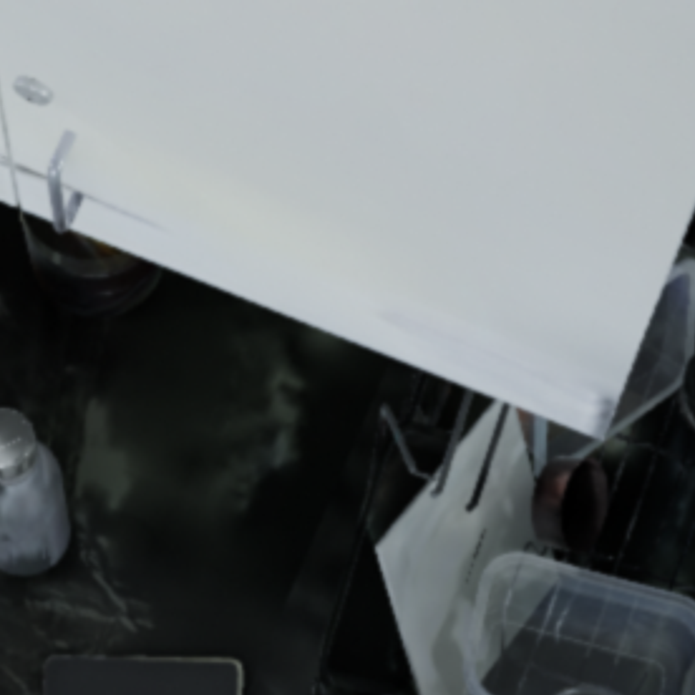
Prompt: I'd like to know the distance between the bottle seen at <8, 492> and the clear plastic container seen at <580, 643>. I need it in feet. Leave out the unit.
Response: 1.4

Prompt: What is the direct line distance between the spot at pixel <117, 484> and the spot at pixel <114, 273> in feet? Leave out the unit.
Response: 0.6

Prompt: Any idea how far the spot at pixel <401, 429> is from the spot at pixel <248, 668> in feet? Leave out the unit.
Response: 1.0

